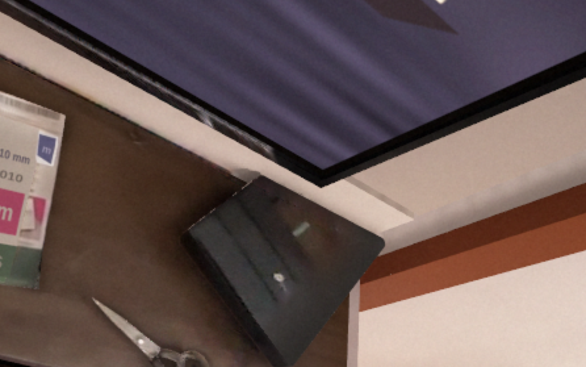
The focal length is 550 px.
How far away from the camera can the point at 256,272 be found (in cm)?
59.9

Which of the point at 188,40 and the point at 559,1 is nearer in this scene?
the point at 559,1

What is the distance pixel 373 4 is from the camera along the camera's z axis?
0.328m

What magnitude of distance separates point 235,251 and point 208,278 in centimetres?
4.0

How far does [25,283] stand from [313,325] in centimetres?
31.1

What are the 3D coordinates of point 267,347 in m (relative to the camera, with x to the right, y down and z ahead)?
(-0.028, 0.177, 0.588)

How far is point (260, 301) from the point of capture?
0.589 meters

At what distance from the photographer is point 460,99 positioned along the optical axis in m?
0.392

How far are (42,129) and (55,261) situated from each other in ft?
0.420

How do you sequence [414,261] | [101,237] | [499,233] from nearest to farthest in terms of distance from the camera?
[101,237] → [499,233] → [414,261]

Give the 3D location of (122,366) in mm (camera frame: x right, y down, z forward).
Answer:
(-157, 169, 499)

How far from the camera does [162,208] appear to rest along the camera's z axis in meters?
0.588

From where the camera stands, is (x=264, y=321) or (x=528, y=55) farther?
(x=264, y=321)

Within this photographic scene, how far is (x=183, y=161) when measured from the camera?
0.629 meters

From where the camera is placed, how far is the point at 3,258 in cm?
46.1

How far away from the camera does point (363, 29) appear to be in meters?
0.346

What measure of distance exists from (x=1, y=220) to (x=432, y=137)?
1.216ft
